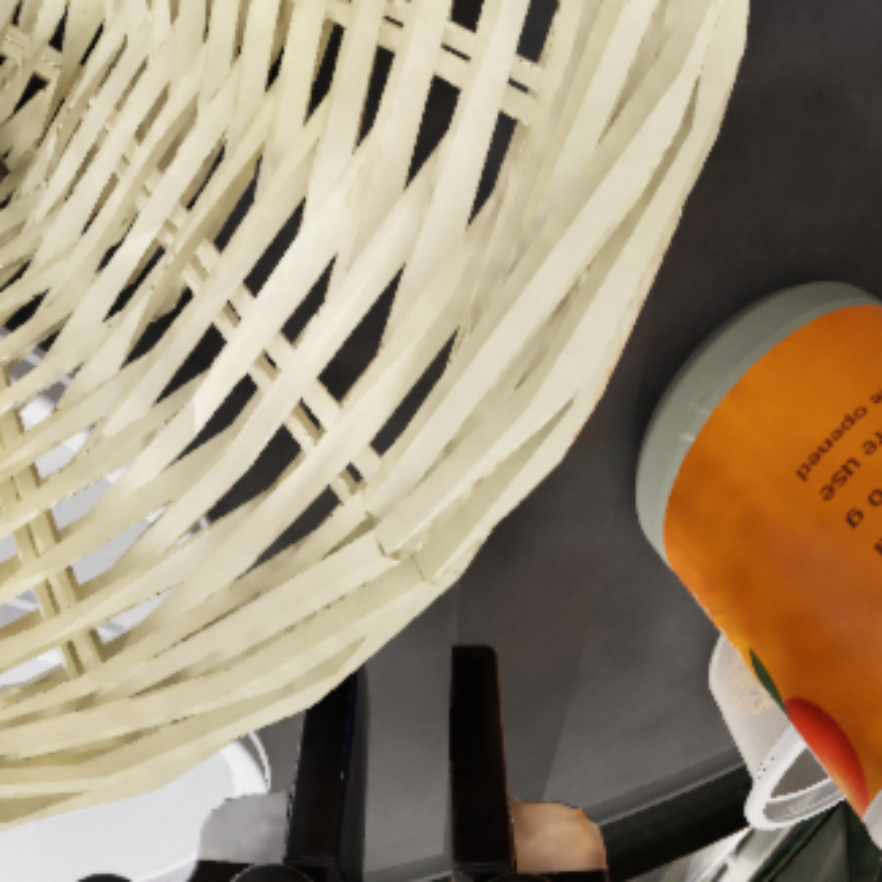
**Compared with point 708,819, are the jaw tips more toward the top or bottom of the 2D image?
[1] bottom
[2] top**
2

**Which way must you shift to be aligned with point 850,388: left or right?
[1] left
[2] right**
2

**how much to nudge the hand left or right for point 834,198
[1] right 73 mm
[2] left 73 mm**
1

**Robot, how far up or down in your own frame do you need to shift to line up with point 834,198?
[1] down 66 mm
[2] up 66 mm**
2

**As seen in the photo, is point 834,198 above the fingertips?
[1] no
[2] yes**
2

